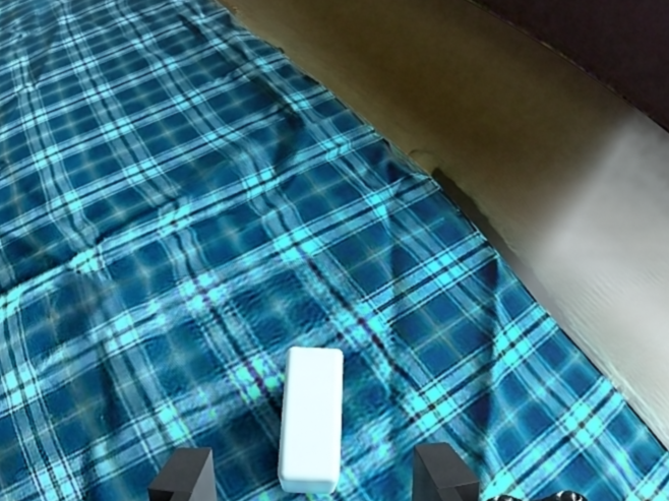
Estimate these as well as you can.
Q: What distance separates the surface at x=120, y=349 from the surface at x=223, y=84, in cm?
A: about 15.0 centimetres
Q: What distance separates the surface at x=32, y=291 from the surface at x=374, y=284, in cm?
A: about 13.2 centimetres
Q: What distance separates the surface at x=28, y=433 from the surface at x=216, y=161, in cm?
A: about 13.6 centimetres
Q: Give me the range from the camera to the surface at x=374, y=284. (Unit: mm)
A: about 181 millimetres
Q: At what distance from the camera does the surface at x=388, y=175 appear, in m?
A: about 0.211 metres
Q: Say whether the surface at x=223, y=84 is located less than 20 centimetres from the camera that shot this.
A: no
